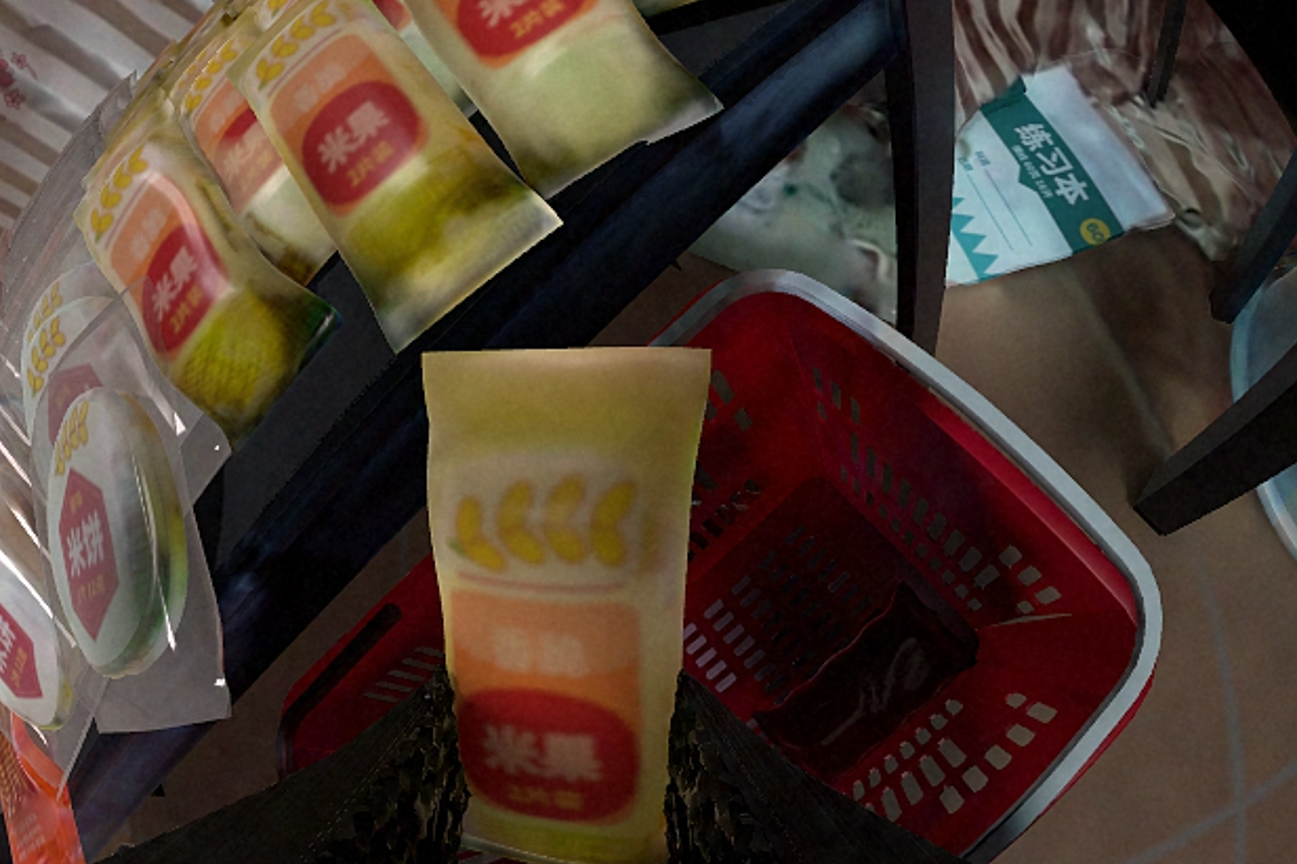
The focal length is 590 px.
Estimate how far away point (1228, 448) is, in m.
0.203
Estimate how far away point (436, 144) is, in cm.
10.0
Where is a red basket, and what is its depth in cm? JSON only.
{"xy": [1110, 644], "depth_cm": 14.1}
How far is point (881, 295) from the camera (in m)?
0.512
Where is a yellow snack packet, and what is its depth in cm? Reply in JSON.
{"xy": [560, 684], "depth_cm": 7.3}
